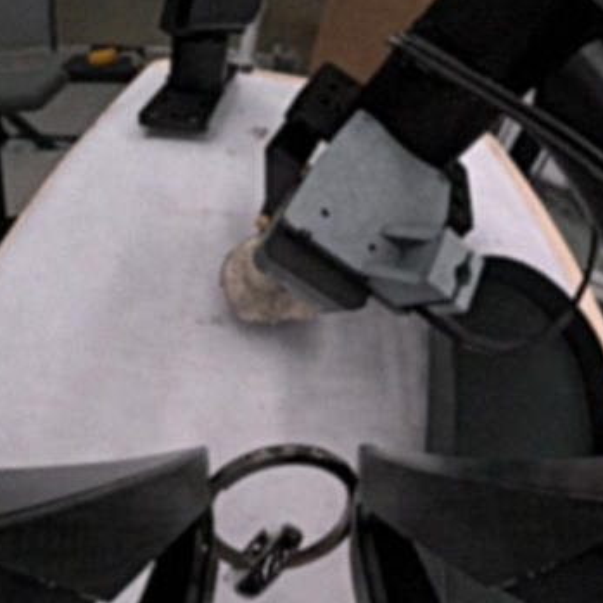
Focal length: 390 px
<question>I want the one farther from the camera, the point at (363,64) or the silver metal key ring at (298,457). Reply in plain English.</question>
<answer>The point at (363,64), by depth.</answer>
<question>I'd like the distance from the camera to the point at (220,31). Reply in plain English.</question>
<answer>About 324mm.</answer>
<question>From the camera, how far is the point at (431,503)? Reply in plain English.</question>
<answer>34mm, roughly.</answer>
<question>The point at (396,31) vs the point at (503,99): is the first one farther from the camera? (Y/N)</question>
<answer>Y</answer>
